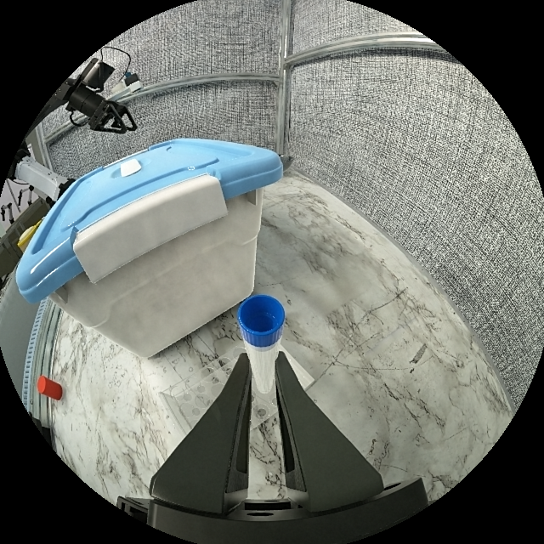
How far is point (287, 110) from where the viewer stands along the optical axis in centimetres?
62.8

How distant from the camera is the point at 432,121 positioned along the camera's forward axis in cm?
20.3

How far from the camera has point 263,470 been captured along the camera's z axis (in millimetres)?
118

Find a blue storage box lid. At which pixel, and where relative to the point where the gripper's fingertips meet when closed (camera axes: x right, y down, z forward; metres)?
[111, 184], offset (-0.147, -0.128, 0.031)

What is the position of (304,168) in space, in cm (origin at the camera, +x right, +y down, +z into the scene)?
(12.9, -40.7, 68.6)

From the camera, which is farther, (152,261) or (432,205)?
(432,205)

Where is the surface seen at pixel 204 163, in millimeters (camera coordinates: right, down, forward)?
(-56, -89, 136)

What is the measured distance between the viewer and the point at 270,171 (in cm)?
13.0

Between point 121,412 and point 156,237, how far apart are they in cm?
22.3

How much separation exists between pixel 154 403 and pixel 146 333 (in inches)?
3.43

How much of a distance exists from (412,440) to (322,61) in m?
0.889

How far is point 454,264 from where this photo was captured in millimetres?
267

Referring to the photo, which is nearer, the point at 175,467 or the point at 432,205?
the point at 175,467

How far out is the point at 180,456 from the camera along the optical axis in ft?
0.099

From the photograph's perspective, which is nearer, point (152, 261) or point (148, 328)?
point (152, 261)

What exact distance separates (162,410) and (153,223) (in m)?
0.198

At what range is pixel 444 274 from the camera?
29.0 cm

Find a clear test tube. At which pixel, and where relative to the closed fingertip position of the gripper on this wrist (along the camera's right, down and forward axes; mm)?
(257, 356), offset (-1, -12, -23)

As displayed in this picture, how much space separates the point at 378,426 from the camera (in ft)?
0.471
